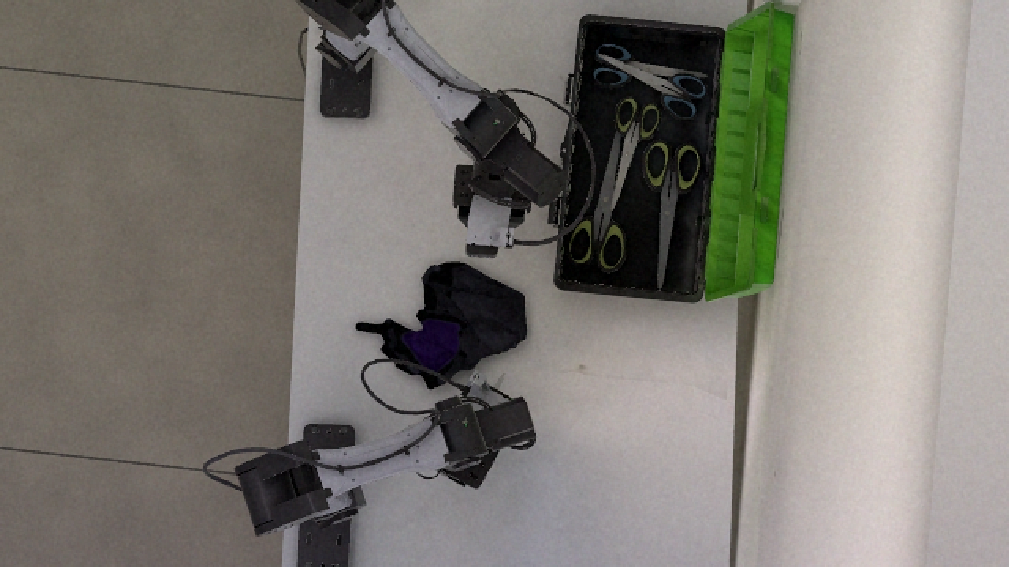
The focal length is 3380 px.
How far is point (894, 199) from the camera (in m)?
2.97
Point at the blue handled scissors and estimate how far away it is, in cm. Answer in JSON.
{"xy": [628, 59], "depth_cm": 461.7}
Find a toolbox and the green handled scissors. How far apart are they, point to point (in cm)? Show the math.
Toolbox: pixel (733, 118), depth: about 452.7 cm
Green handled scissors: pixel (666, 226), depth: about 459.1 cm
Gap in the image plane: about 16.7 cm
Depth gap = 459.1 - 452.7 = 6.4 cm
Straight-line distance = sqrt(gap in the image plane^2 + depth gap^2) = sqrt(16.7^2 + 6.4^2) = 17.9 cm
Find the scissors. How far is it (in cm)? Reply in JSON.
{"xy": [656, 82], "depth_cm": 461.2}
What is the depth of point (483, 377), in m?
4.40
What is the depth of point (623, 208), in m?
4.60
